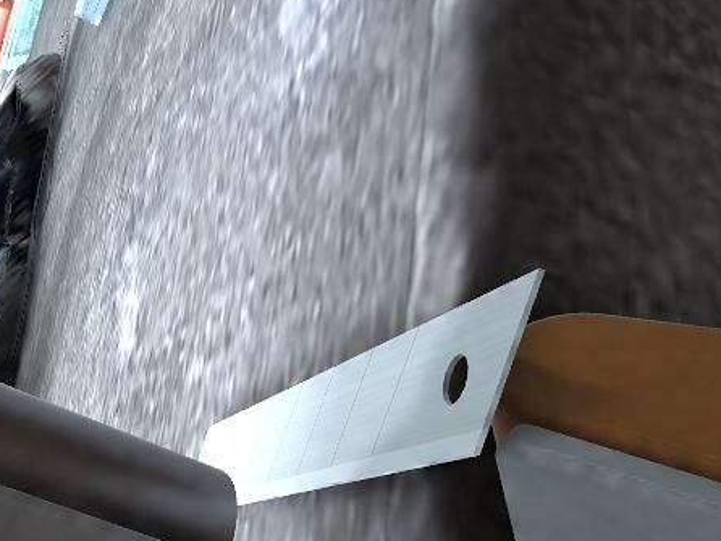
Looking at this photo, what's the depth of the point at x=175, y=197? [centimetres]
25
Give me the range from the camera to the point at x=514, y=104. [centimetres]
13
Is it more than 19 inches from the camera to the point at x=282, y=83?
No
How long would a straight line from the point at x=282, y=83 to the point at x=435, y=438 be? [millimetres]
115
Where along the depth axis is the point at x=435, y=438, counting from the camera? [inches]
4
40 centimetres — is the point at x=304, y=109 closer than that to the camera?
Yes
